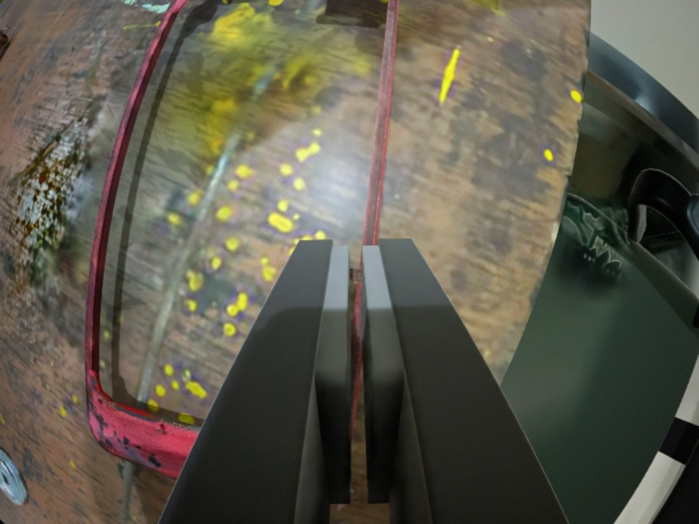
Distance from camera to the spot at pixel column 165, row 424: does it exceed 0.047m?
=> yes
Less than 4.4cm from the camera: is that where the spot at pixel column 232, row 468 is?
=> yes
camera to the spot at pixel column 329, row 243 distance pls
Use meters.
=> Looks like 0.062m.
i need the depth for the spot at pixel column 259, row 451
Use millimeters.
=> Maybe 21mm.
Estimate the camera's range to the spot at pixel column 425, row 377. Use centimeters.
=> Somewhere near 2.8cm.
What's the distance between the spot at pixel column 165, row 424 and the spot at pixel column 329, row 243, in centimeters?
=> About 6.2cm.
